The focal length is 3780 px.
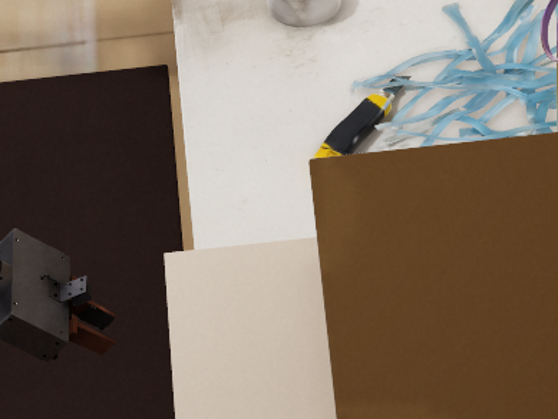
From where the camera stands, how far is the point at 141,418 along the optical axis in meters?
5.137

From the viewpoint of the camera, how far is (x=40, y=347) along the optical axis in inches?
176.28

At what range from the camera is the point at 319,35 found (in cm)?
460.8

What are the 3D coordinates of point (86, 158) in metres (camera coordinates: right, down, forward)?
(-0.280, -0.074, 5.513)

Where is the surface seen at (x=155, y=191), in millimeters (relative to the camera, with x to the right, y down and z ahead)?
(-178, -26, 5452)

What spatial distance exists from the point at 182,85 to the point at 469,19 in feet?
1.184

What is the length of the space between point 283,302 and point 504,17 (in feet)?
2.732

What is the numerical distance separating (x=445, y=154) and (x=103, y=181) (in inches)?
67.20

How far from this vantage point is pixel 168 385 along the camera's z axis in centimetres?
517.7

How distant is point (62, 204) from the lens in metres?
5.448

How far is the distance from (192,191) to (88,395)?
2.661 ft

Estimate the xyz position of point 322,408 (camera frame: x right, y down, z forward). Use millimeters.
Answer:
(43, 198, 3773)

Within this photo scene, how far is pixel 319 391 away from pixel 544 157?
0.327 metres

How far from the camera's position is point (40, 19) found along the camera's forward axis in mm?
5754

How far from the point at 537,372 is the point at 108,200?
1.921 meters

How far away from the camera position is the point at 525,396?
3.577 meters

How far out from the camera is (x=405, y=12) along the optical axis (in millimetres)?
4625

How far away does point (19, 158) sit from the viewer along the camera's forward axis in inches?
217.51
